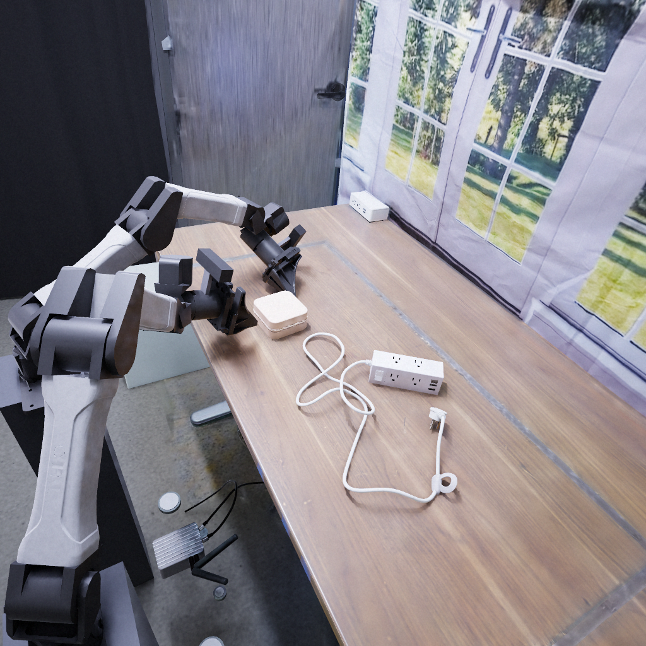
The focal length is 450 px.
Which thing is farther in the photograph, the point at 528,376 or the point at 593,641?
the point at 528,376

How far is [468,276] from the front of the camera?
1256 mm

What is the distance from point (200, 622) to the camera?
1316mm

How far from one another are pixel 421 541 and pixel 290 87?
2.418 meters

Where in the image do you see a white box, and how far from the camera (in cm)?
(372, 204), 148.0 cm

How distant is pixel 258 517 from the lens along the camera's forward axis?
1576mm

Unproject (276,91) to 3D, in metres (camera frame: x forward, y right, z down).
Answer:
(2.429, -0.252, -1.245)

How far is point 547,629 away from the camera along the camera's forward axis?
595 millimetres

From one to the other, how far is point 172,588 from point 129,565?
176 millimetres

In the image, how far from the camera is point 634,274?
856 mm

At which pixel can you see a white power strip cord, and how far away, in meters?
(437, 412), 0.817 meters

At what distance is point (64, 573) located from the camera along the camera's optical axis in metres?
0.463

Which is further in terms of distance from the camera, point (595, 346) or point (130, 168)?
point (130, 168)

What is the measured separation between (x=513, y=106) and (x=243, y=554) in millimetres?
1481

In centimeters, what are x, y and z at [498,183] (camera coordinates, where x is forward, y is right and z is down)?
(105.7, 40.9, -32.5)

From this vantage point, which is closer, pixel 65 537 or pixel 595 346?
pixel 65 537

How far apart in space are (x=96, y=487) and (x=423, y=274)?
38.36 inches

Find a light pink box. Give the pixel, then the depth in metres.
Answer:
(278, 313), 0.988 metres

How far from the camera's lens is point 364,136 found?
1473 mm

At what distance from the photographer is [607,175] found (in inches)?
33.42
